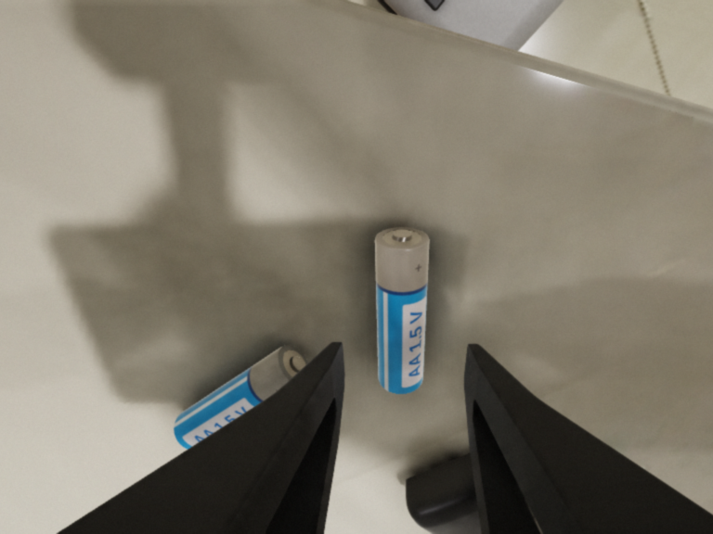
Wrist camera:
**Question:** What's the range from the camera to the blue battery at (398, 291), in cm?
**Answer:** 10.8 cm

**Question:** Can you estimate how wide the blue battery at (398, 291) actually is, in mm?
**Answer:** 14 mm

